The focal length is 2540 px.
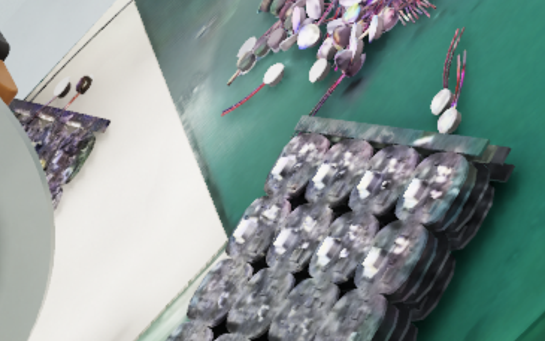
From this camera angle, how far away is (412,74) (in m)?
0.81

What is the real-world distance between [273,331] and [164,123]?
0.619 feet

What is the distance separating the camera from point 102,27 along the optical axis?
1.01m

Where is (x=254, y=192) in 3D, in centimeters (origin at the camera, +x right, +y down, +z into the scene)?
(-0.6, 0.7, 84.2)

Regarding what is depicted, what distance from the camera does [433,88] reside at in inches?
31.14

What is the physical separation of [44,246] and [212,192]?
64mm

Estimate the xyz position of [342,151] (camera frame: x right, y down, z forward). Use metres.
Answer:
(0.021, -0.006, 0.777)

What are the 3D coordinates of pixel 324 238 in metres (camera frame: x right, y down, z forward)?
(0.016, 0.020, 0.755)

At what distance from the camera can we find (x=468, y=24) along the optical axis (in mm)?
797

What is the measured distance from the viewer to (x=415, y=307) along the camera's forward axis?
2.370 ft

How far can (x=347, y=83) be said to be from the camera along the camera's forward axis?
836mm

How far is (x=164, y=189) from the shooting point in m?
0.89

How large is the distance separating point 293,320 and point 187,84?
204 mm

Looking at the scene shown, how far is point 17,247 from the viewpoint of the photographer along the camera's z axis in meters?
0.84

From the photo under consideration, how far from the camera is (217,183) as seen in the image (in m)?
0.87
